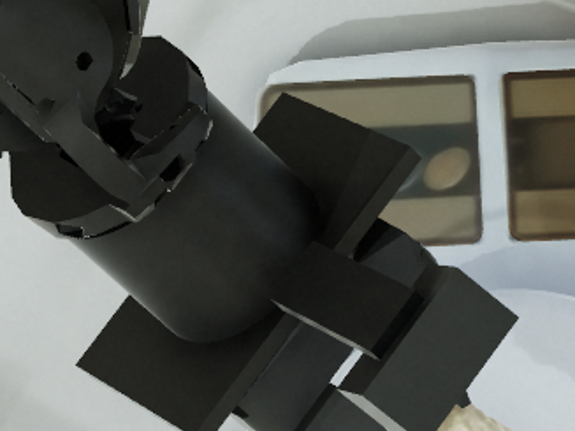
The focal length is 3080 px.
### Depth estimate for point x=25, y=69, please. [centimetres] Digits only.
78

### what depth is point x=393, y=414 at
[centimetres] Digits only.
80

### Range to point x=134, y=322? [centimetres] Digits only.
89

